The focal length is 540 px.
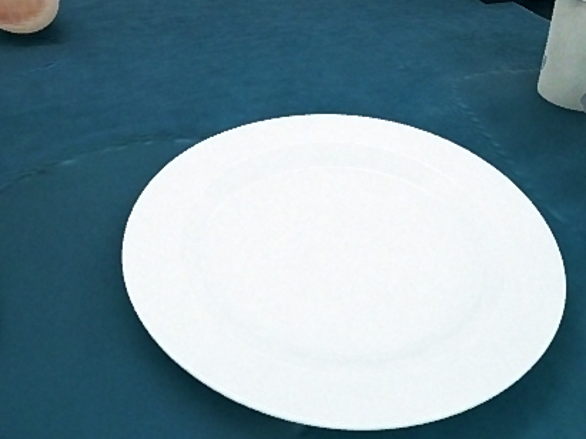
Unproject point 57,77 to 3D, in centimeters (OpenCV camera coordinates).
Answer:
(-17.5, -10.6, 41.4)

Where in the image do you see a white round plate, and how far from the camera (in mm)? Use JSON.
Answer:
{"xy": [341, 260], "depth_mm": 264}

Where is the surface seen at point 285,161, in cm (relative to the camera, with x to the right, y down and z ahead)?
(-0.4, -3.4, 31.9)

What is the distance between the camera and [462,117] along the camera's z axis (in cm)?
38.0

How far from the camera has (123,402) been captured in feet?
0.704

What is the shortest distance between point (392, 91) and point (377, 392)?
268mm

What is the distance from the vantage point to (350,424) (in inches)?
7.27

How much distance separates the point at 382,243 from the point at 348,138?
82 mm

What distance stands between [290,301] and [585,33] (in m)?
0.281

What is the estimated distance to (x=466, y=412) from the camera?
21.0 cm

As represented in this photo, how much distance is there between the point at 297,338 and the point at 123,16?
0.400 meters

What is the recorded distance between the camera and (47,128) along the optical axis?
36.0 cm

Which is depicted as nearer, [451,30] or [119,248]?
[119,248]

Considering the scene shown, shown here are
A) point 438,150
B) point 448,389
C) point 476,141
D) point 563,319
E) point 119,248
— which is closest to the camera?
point 448,389

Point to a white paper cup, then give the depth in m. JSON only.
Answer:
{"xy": [579, 34], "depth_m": 0.356}

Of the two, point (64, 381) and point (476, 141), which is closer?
point (64, 381)

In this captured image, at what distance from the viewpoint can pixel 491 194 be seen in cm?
28.5

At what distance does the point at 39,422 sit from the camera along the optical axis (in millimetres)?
209

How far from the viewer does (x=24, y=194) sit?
1.014ft
